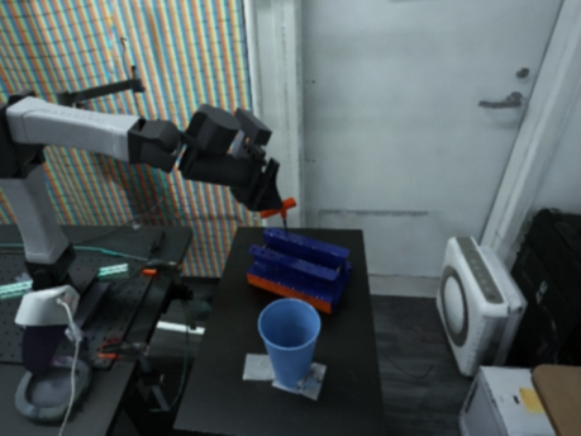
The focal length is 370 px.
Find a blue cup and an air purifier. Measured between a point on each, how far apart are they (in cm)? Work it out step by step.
Blue cup: at (287, 331), depth ≈ 61.4 cm
Air purifier: at (468, 274), depth ≈ 145.7 cm
Gap across the image ≈ 76.3 cm
Depth gap = 145.7 - 61.4 = 84.3 cm
Distance = √(gap across the image² + depth gap²) = √(76.3² + 84.3²) = 113.7 cm
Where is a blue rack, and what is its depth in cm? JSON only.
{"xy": [296, 262], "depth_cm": 72.1}
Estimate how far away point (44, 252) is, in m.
0.71
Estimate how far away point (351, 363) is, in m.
0.63
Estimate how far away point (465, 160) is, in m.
1.61
